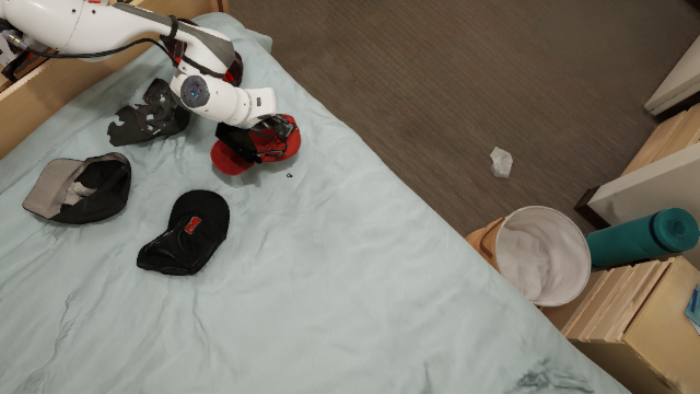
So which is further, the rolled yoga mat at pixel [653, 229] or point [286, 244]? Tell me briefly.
the rolled yoga mat at pixel [653, 229]
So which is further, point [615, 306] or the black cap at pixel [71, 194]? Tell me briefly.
point [615, 306]
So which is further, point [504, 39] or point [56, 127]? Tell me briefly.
point [504, 39]
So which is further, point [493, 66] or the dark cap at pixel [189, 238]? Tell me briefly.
point [493, 66]
